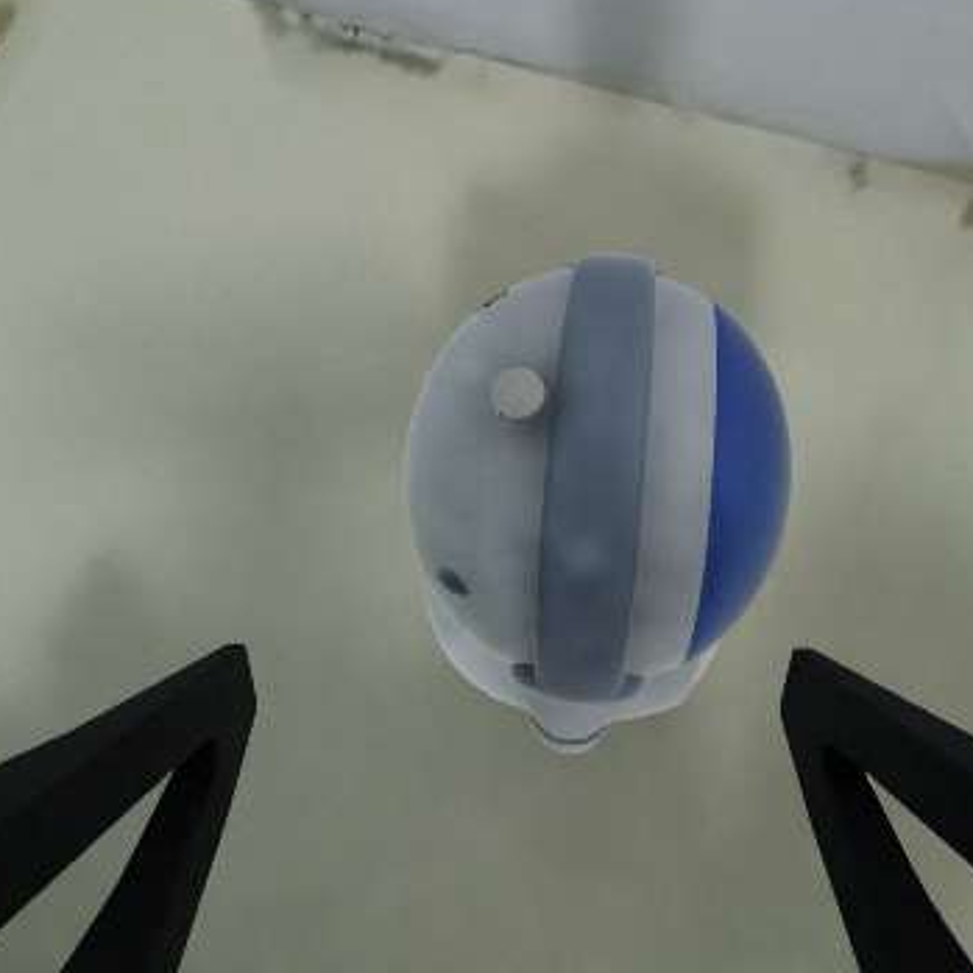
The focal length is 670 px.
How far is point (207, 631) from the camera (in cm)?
31.5
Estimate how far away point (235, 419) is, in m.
0.343
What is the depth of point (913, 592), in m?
0.271
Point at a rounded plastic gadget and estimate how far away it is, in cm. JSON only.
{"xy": [570, 492], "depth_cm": 11.7}
